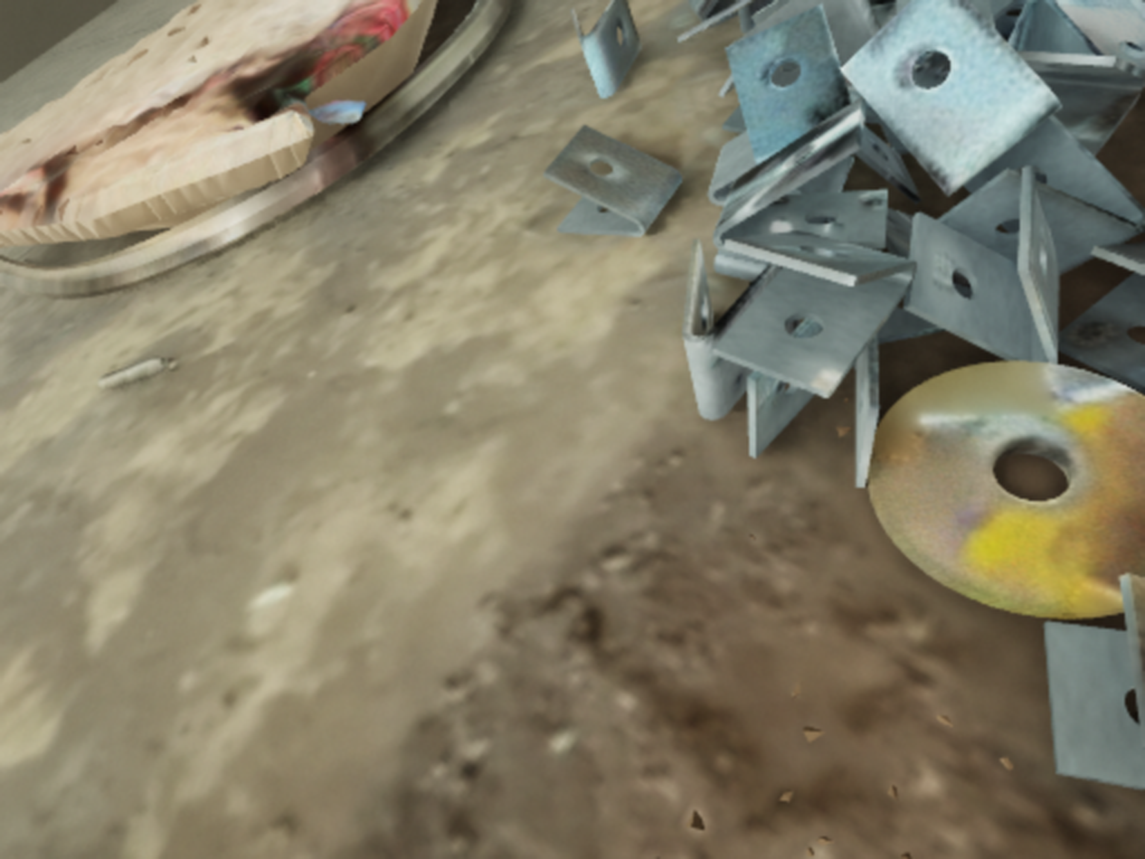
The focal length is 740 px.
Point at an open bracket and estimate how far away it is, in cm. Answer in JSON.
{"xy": [980, 121], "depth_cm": 17.5}
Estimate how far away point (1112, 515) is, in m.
0.157
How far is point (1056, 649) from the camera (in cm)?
14.6
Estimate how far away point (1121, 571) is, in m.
0.150
